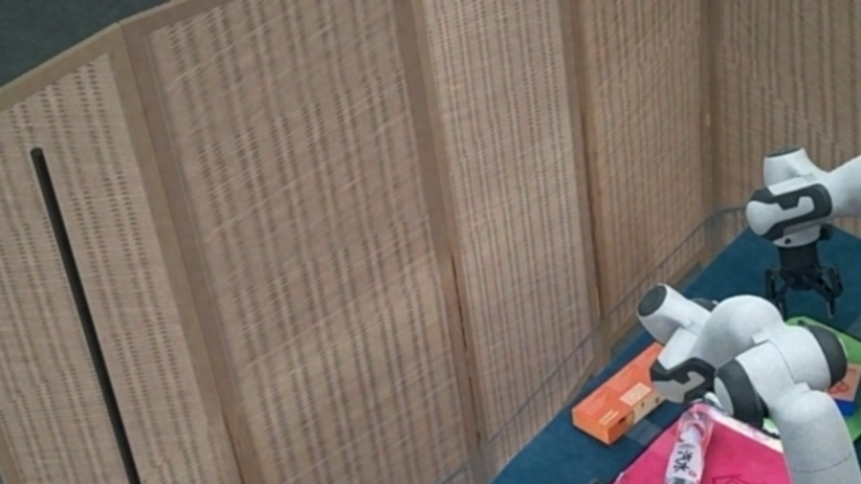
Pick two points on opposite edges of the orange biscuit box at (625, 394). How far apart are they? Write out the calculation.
True size ≈ 9.8 cm
Opposite edges: (611, 377), (643, 415)
Size in the image = √((643 - 611)² + (415 - 377)²) = 50 px
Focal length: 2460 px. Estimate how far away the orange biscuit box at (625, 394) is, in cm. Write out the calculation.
Distance from the camera = focal length × true size / size in the image = 2460 × 9.8 / 50 = 482.2 cm
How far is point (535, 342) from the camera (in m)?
5.424
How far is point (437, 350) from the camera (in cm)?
506.4
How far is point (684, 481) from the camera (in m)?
4.539
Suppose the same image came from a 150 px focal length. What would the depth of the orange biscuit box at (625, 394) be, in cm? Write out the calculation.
Distance from the camera = focal length × true size / size in the image = 150 × 9.8 / 50 = 29.4 cm
